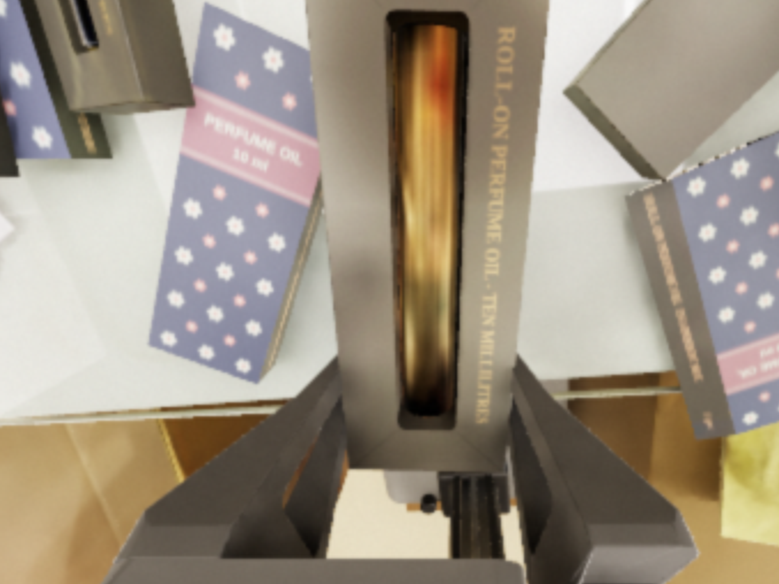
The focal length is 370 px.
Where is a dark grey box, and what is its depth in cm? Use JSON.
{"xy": [750, 33], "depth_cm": 14.5}
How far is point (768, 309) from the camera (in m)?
0.198
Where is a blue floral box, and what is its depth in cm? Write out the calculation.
Position in the image: (212, 306)
Edges: (219, 369), (274, 35)
Size in the image = √((274 − 219)² + (369 − 35)²) = 338 px
Physical size ≈ 16.2 cm
Depth = focal length × physical size / size in the image = 370 × 16.2 / 338 = 17.7 cm
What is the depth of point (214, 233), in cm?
17.5
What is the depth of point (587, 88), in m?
0.153
